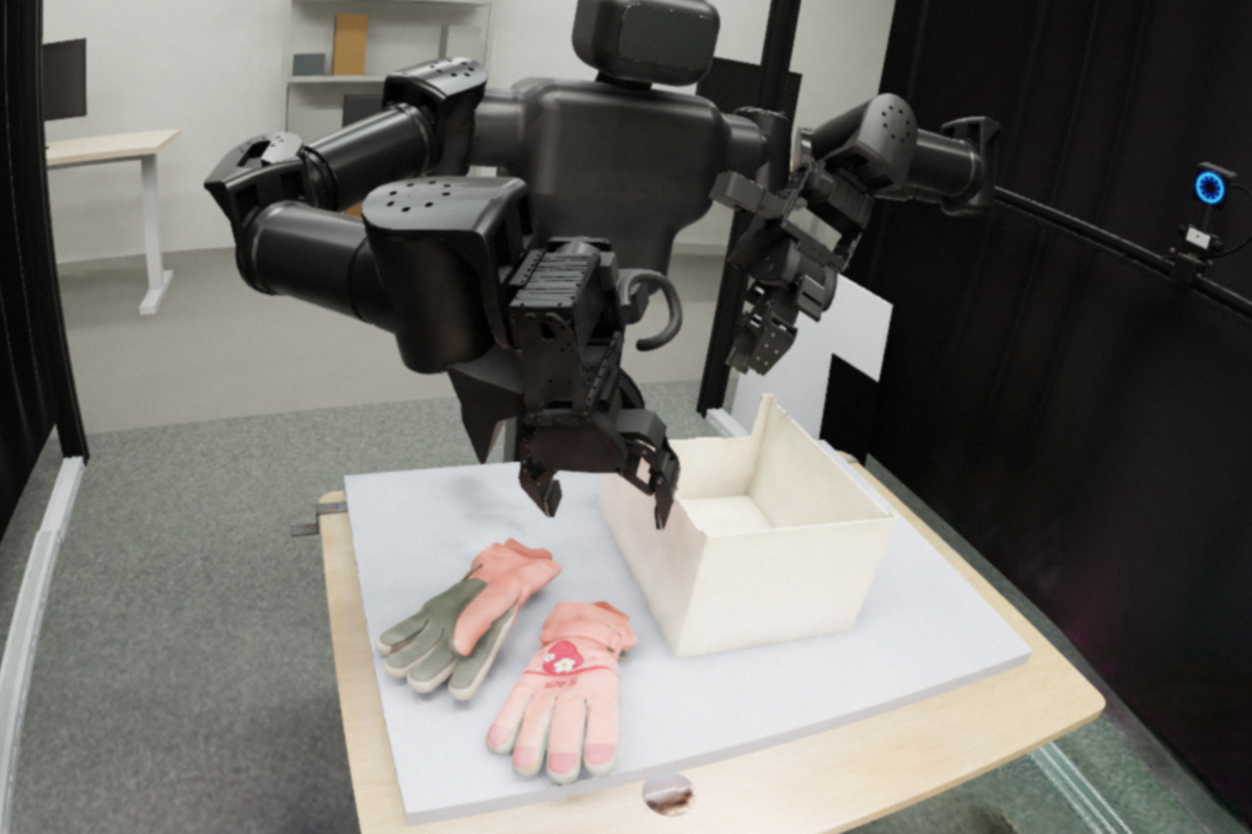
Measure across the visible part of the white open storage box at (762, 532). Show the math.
Real size ≈ 25.3 cm
Opposite edges: (642, 593), (859, 485)
Size in pixels = √((859 - 642)² + (593 - 485)²) = 242 px
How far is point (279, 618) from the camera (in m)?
1.553
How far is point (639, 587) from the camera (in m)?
0.817
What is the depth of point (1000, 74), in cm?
149.9
